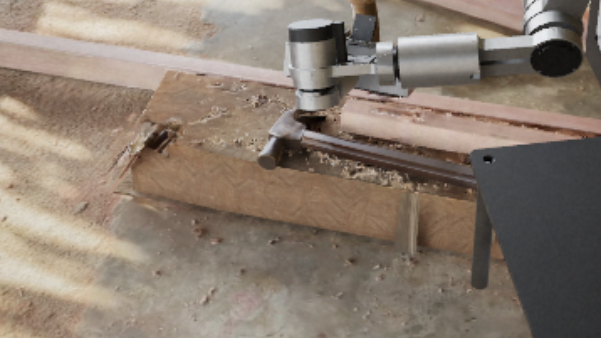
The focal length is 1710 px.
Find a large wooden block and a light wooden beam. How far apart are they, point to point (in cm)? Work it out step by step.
Large wooden block: at (225, 140), depth ≈ 223.9 cm
Light wooden beam: at (408, 120), depth ≈ 220.7 cm
Offset across the image ≈ 23.7 cm
Depth offset = 223.9 - 220.7 = 3.2 cm
Straight-line distance = √(offset across the image² + depth offset²) = √(23.7² + 3.2²) = 23.9 cm
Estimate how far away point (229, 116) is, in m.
2.28
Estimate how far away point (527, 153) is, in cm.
183.0
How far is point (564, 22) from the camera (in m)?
1.94
